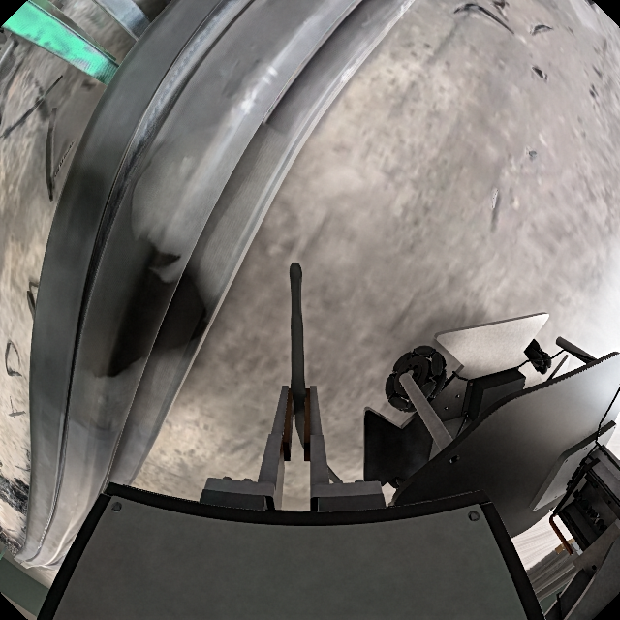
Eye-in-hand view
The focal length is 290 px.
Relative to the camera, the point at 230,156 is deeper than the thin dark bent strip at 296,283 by 17.7cm.
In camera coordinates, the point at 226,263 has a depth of 41.5cm.
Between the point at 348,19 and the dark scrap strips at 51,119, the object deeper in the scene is the dark scrap strips at 51,119.
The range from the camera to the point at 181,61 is 24.4cm.
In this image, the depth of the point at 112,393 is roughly 38.8cm.
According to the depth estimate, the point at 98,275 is 31.8cm from the camera.
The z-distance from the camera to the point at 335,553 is 6.2cm.
